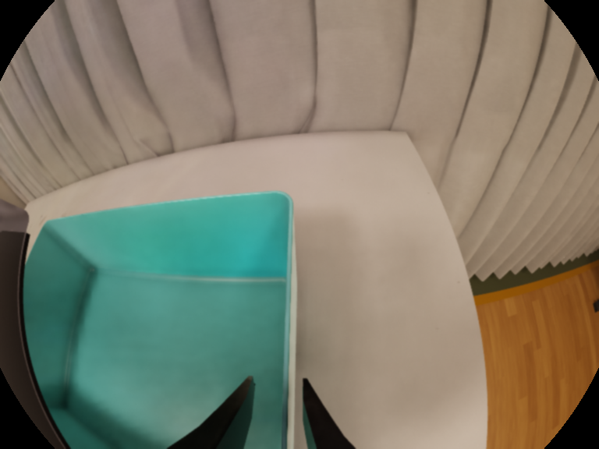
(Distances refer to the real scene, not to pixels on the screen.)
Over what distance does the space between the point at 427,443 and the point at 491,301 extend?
1058 mm

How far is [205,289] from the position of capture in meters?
0.211

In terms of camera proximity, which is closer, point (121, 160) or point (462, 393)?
point (462, 393)

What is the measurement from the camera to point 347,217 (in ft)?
0.812

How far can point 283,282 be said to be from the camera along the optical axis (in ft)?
0.683

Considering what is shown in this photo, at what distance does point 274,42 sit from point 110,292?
389 millimetres

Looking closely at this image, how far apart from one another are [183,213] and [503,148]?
569 mm

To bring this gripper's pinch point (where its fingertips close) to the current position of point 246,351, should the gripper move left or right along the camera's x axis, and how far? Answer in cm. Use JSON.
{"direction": "left", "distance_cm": 3.6}

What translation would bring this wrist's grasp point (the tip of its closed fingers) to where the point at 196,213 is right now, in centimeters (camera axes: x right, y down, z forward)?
(-6.3, -8.1, 6.3)

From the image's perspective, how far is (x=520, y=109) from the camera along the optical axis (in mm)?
250

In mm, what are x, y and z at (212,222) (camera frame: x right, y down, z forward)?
(-63, -1, 157)

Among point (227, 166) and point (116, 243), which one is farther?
point (227, 166)

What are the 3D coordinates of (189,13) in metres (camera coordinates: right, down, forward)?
(-0.147, -0.281, 0.186)

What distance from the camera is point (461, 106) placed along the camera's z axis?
0.927ft

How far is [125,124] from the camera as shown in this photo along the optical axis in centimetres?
31.1

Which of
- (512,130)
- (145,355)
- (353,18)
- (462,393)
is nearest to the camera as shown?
(462,393)

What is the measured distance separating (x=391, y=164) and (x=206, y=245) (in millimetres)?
254

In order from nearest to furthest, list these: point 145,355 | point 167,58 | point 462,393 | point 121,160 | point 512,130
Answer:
point 462,393, point 145,355, point 167,58, point 512,130, point 121,160

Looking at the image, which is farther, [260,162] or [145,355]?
[260,162]

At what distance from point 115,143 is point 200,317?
427 millimetres

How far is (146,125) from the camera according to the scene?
1.048 ft

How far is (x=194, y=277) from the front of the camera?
0.219 m

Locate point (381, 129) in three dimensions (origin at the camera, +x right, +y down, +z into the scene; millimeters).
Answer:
(138, -159, 344)

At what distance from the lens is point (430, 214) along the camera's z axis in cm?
23.6

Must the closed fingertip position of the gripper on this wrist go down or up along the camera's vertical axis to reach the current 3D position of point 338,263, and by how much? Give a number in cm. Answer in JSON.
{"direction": "up", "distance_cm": 3.6}

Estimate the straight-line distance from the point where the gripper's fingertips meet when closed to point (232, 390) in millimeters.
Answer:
104

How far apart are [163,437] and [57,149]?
69.0 cm
